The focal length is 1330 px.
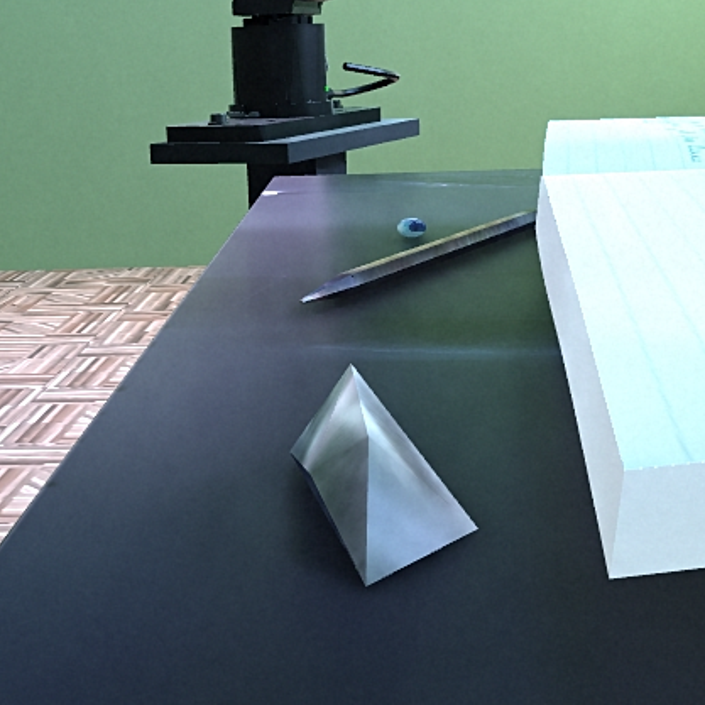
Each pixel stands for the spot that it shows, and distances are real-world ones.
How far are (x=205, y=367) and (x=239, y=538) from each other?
0.12 meters

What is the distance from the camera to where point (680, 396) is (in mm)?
153

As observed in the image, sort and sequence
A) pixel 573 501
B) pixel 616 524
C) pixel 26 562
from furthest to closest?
pixel 573 501, pixel 26 562, pixel 616 524

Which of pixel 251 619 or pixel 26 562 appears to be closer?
pixel 251 619

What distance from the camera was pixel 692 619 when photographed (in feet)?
0.56

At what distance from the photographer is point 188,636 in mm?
168

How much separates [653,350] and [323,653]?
0.06m

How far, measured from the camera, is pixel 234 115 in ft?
2.88

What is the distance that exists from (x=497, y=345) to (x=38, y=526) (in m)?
0.15

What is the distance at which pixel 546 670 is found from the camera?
6.19 inches

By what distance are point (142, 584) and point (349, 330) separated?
170 mm

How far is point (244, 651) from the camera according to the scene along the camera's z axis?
164 mm

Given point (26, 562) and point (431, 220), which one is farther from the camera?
point (431, 220)

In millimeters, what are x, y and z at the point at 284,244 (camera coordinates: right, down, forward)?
(-26, -41, 504)

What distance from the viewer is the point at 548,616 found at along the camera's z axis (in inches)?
6.78

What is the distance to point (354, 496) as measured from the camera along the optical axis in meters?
0.19

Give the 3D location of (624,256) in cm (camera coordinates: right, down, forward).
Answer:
(4.6, -1.6, 22.8)
